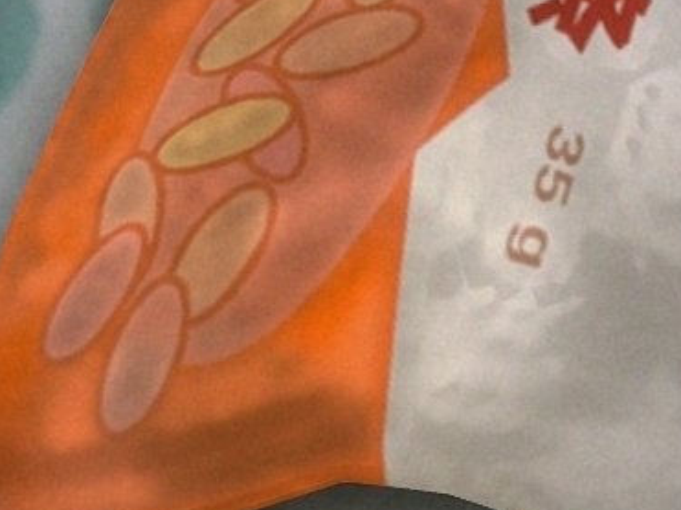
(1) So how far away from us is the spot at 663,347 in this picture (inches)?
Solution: 8.5 inches
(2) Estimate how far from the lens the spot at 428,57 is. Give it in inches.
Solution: 9.0 inches
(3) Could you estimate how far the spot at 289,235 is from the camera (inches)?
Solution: 8.9 inches
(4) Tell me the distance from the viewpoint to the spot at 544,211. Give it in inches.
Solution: 8.8 inches
